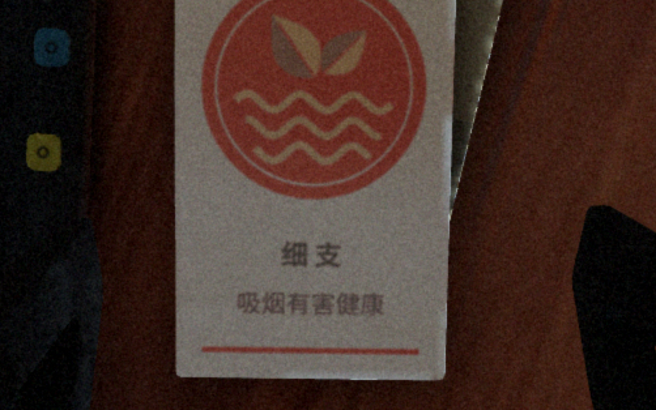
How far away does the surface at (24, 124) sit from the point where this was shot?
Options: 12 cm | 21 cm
21 cm
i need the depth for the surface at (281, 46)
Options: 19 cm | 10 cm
19 cm
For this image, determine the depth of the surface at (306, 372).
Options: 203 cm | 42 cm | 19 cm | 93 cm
19 cm
